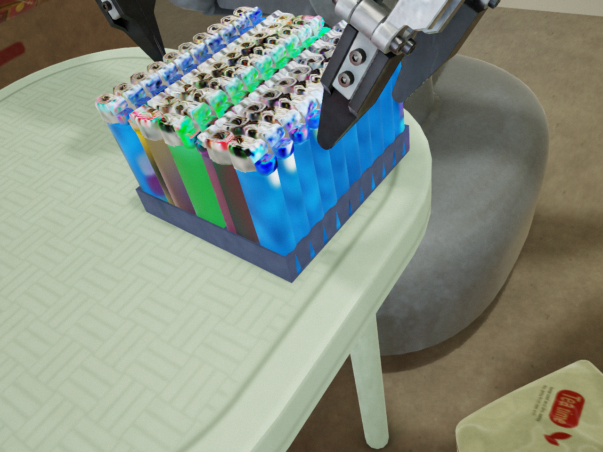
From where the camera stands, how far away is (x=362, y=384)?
60.1 centimetres

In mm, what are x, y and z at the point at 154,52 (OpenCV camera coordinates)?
(-90, -106, 328)

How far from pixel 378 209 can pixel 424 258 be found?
33.7 centimetres

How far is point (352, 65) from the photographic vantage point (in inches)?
7.65

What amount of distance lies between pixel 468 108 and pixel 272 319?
61.7cm

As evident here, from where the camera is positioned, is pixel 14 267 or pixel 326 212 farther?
pixel 14 267

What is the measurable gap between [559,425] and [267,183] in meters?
0.375

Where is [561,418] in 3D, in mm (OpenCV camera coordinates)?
(228, 169, 470)

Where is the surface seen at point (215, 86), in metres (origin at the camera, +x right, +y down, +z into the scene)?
(-0.045, -0.074, 0.284)

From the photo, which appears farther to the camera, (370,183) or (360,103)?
(370,183)

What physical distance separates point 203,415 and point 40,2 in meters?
0.927

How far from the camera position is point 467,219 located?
65.2cm

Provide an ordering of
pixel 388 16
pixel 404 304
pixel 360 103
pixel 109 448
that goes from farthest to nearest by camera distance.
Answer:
1. pixel 404 304
2. pixel 109 448
3. pixel 360 103
4. pixel 388 16

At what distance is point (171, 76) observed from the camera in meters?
0.309

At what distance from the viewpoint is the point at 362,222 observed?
1.014 ft

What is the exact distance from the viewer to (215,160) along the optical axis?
253 mm

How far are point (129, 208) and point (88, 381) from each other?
12.6 centimetres

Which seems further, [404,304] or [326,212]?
[404,304]

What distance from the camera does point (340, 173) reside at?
29.0 cm

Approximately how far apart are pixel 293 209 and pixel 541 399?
36.3 cm

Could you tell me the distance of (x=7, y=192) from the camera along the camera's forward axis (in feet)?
1.278

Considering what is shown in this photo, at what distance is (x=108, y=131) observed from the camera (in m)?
0.428

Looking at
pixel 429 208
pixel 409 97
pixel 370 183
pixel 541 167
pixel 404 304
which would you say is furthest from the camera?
pixel 541 167
